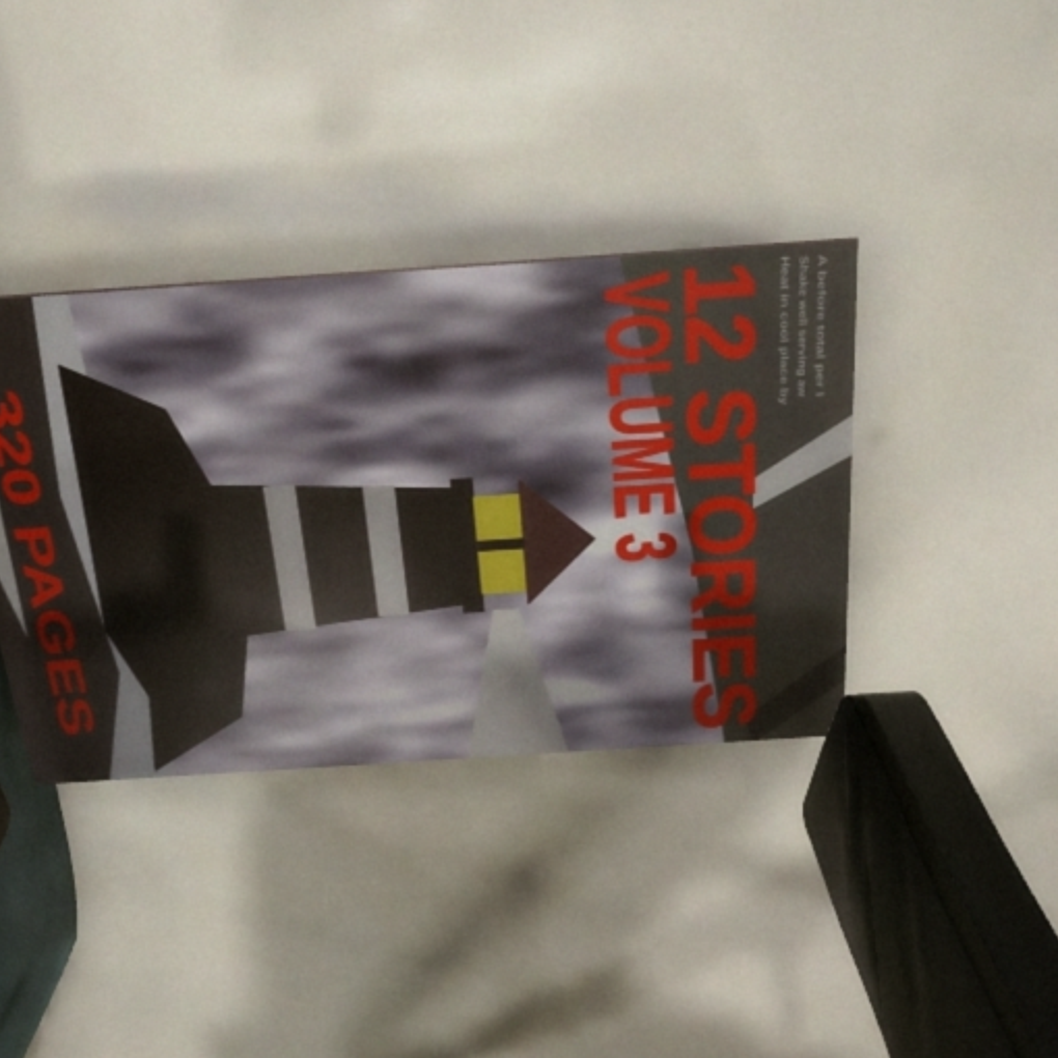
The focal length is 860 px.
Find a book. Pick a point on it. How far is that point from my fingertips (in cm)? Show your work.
Where the fingertips would meet: at (412, 649), depth ≈ 10.0 cm
Book: at (621, 488), depth ≈ 16.6 cm
Ahead = object depth - fingertip depth = 16.6 - 10.0 = 6.6 cm
Right of the fingertips ≈ 3.6 cm
Down from the fingertips ≈ -1.4 cm
Distance = √(ahead² + right² + down²) = √(6.6² + 3.6² + (-1.4)²) = 7.6 cm
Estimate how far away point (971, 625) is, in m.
0.208
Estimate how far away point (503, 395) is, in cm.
16.1
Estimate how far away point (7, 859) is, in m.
0.201
